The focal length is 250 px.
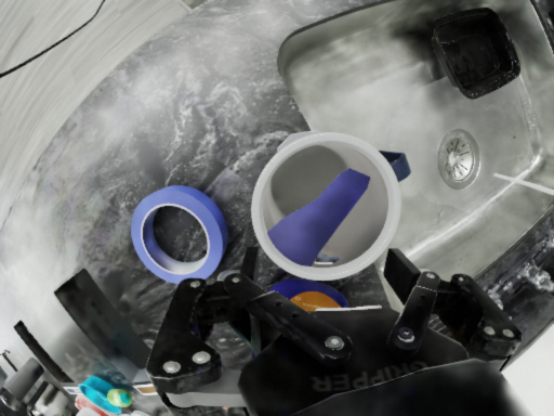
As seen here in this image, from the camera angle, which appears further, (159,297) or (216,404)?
(159,297)

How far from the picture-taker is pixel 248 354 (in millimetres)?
310

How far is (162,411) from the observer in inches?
14.89

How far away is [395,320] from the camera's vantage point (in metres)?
0.083

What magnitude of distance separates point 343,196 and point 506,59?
21.24 inches

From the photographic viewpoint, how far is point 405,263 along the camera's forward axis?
13.0 centimetres

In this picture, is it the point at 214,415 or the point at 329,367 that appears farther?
the point at 214,415

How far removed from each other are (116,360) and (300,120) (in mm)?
540

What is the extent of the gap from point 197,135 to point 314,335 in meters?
0.218

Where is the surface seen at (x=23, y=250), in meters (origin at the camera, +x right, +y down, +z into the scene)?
(-0.481, 0.081, 0.283)

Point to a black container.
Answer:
[478,33]

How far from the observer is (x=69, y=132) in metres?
0.229

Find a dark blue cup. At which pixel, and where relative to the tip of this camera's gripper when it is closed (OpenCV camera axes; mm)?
(334, 204), offset (4, -34, -23)

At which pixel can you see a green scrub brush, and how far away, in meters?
(115,397), 0.296 meters

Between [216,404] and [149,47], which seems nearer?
[216,404]

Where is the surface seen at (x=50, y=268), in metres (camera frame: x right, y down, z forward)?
(-0.391, 0.104, 0.287)

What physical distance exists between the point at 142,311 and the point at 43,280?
24.0 centimetres

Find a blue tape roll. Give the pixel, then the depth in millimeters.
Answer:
(210, 226), 231 millimeters

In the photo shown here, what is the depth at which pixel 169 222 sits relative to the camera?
0.258 m

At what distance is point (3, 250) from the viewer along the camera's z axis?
28.8 cm

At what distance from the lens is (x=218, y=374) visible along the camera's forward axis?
0.206 ft
